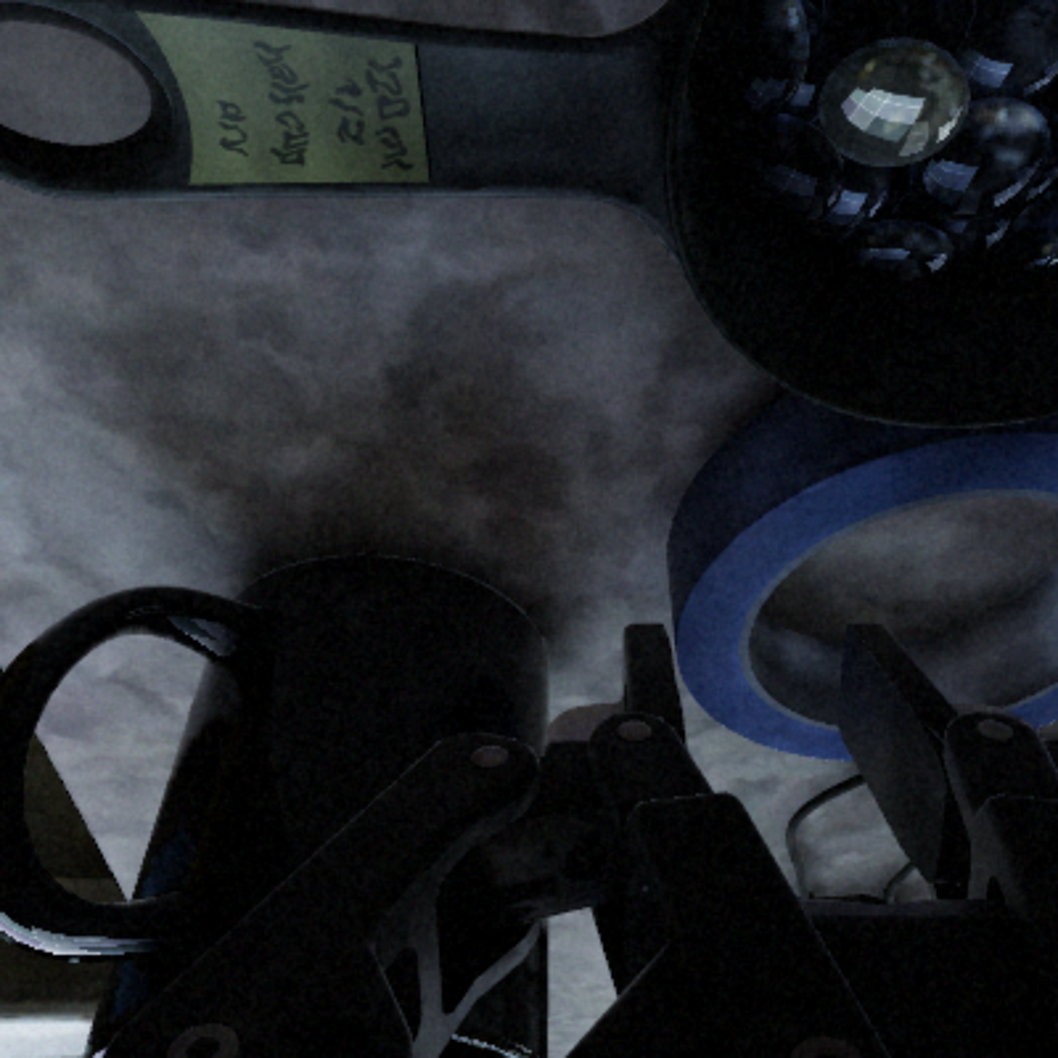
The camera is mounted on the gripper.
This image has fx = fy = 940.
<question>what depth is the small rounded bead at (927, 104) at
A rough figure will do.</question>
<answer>~11cm</answer>
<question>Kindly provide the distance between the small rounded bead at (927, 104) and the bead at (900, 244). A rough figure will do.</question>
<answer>~2cm</answer>
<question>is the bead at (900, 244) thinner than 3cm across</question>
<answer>yes</answer>
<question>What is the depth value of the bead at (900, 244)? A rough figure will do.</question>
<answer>~13cm</answer>
